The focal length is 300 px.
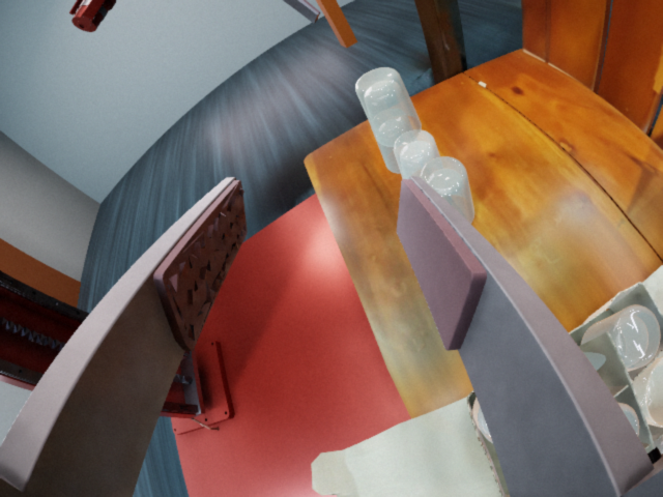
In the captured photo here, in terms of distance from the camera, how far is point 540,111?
0.285m

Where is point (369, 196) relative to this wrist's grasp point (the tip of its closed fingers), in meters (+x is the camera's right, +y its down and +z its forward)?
(0.047, -0.048, 0.249)

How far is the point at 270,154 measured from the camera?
127.2 cm

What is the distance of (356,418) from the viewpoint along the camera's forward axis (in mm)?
387

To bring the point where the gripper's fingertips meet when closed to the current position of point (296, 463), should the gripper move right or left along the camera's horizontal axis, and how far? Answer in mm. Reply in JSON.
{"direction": "left", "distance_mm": 53}

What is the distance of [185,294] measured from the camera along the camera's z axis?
0.172 ft

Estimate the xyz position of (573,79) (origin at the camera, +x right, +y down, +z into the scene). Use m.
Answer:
(0.349, -0.245, 0.277)

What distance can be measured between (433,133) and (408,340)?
0.838 ft

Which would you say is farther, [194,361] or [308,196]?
[308,196]

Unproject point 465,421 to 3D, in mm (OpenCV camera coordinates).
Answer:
(109, 140, 195)

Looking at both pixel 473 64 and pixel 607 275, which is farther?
pixel 473 64

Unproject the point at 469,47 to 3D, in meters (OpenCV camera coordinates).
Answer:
(0.639, -0.932, 1.049)

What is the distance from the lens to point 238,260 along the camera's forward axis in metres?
0.648

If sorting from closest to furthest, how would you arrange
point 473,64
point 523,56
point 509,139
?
point 509,139 < point 523,56 < point 473,64

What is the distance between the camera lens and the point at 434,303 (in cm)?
6.3

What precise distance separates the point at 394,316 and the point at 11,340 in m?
0.502

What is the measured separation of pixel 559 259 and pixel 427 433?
0.193m

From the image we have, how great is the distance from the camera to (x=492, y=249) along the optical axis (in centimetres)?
5.1

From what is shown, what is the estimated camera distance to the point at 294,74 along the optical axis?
1.612 metres

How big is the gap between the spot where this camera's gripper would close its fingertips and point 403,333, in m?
0.197

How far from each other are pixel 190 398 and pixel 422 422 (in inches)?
17.74

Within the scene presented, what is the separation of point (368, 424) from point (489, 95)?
495 mm

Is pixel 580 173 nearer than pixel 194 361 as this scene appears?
Yes

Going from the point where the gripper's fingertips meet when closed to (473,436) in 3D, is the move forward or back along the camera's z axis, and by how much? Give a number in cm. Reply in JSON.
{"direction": "forward", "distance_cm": 9.0}

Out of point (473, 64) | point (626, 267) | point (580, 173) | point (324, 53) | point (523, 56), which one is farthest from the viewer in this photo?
point (324, 53)

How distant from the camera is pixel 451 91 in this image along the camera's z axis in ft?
1.198

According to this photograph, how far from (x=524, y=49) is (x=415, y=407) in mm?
530
